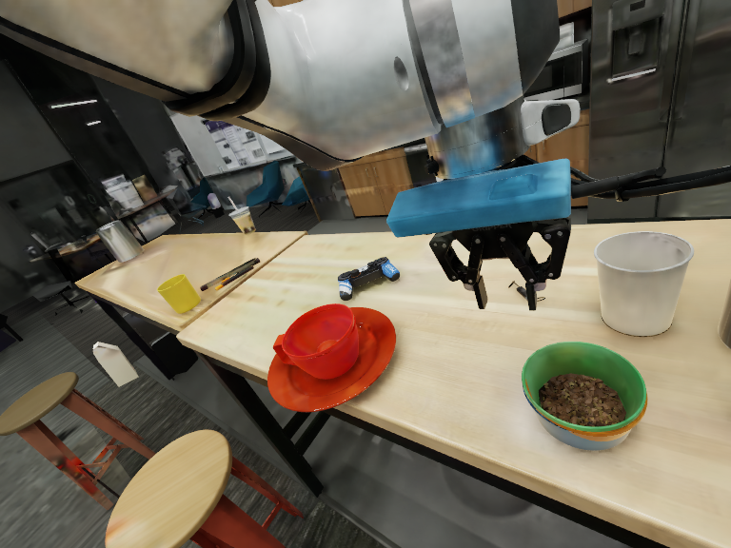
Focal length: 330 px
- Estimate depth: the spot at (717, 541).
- 28.1 centimetres
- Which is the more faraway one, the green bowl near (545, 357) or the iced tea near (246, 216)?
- the iced tea
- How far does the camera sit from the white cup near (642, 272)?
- 40.5 centimetres
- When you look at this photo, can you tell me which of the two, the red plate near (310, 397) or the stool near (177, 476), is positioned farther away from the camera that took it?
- the stool
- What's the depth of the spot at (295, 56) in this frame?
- 17.6 centimetres
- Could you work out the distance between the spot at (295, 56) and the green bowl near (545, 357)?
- 43.5 centimetres
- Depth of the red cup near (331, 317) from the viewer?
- 65.6 centimetres
